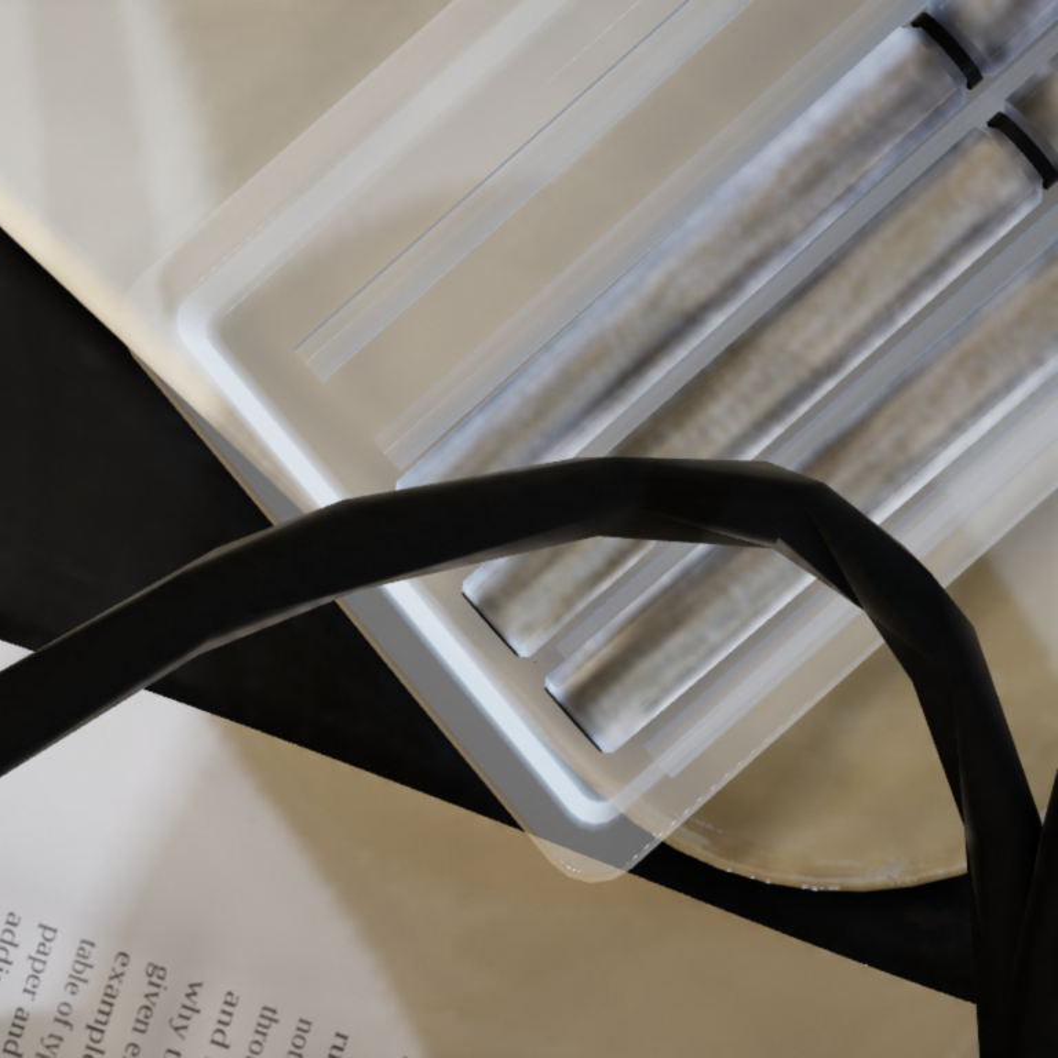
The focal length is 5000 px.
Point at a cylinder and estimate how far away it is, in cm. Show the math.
Position in the image: (908, 250)
Opposite edges: (830, 254), (896, 329)
Size in the image = sqrt((896 - 830)^2 + (329 - 254)^2) = 100 px
Actual size ≈ 1.0 cm
Depth = focal length * actual size / size in the image = 5000 * 1.0 / 100 = 50.0 cm
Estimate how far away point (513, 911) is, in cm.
54.1
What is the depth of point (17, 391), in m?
0.551
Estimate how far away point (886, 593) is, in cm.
32.6
